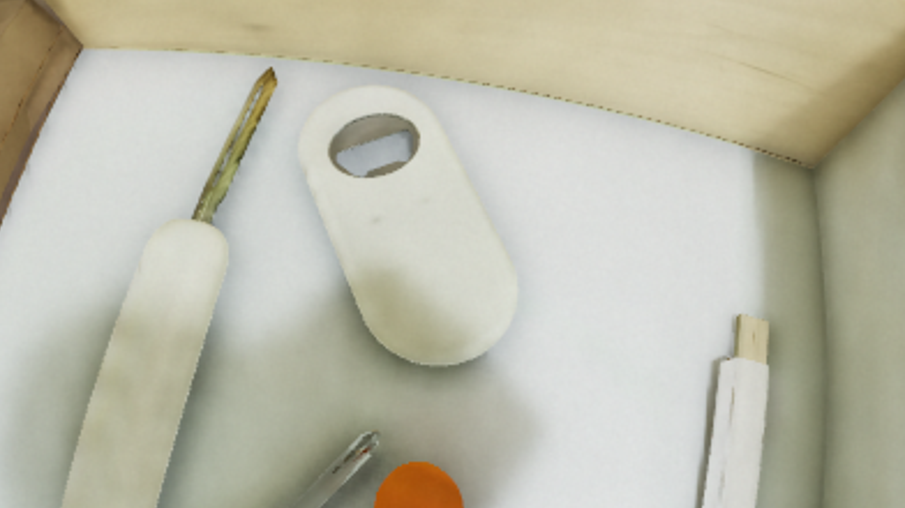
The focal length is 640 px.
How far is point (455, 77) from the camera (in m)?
0.221
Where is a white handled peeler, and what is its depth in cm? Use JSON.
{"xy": [128, 476], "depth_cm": 16.1}
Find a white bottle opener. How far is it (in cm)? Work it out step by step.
Location: (449, 273)
Opposite edges: (339, 258), (475, 190)
Size in the image = √((475 - 339)² + (258 - 190)²) = 152 px
Real size ≈ 4.8 cm
Depth = focal length × real size / size in the image = 640 × 4.8 / 152 = 20.2 cm
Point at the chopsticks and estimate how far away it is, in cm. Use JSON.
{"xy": [723, 504], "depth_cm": 17.8}
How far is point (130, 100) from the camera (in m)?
0.217
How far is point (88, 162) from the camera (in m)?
0.209
